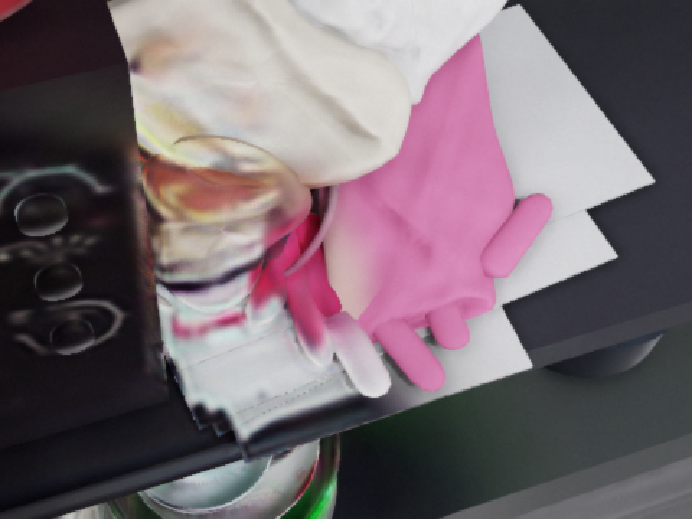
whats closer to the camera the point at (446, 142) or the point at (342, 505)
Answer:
Closer: the point at (446, 142)
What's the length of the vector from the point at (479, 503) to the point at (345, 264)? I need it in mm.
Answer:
Around 373 millimetres, point to point.
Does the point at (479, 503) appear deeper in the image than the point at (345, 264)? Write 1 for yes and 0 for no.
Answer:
1
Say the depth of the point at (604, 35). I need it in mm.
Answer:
About 1008 millimetres.
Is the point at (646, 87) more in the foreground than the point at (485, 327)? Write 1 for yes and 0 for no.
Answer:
0
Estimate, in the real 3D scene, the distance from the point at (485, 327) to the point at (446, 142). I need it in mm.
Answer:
It's about 143 millimetres.
